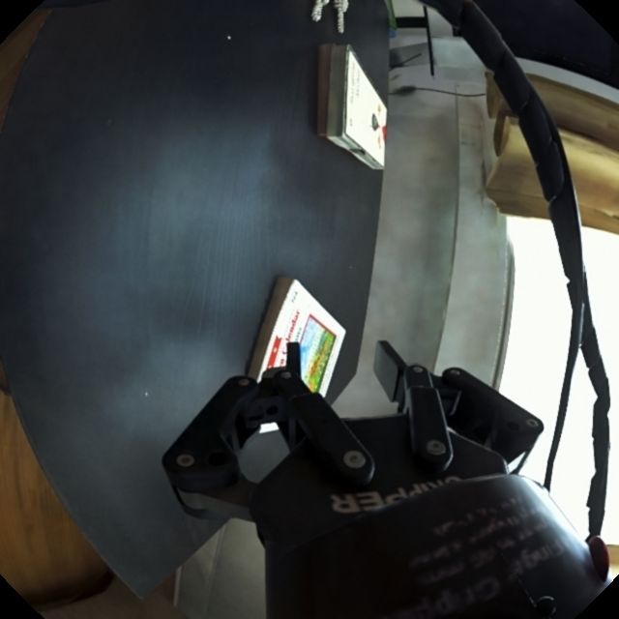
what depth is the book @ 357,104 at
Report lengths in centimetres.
It's roughly 23.1 cm from the lens.

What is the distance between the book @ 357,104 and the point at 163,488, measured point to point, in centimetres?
roughly 36.8 cm

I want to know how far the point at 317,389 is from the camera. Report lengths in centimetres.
It's roughly 34.1 cm from the lens.

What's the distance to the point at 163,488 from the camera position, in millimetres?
The camera is 140 mm from the point at 163,488.

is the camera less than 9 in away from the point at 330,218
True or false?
False

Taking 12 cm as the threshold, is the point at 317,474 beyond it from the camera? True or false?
False

